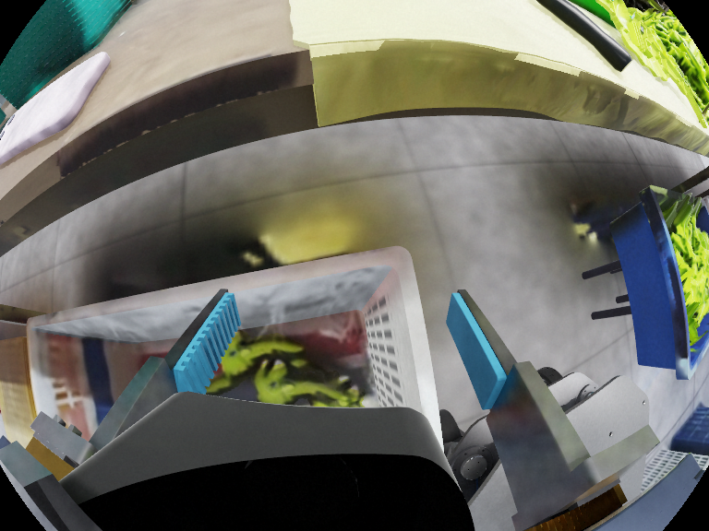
Relative to the camera, the spot at (x=498, y=346) sits at a depth of 8 centimeters.
In this photo, of the blue crate at (x=639, y=238) and the pale pink slab at (x=89, y=91), the more distant one is the blue crate.
The depth at the spot at (x=587, y=85) is 11 centimeters.
The depth of the spot at (x=607, y=399) is 33 centimeters.
In camera coordinates, the spot at (x=330, y=357) has a depth of 71 centimeters.
From the lens, the spot at (x=364, y=274) is about 39 centimeters away.
